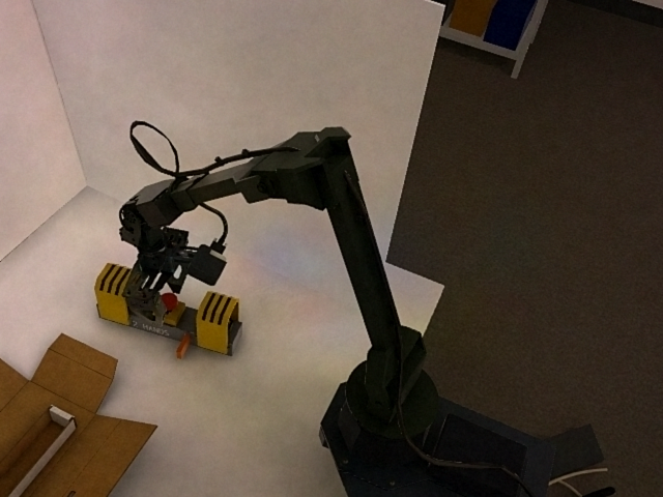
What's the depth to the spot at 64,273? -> approximately 1.168 m
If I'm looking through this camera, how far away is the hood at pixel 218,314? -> approximately 1.024 m
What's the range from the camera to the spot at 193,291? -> approximately 1.174 m
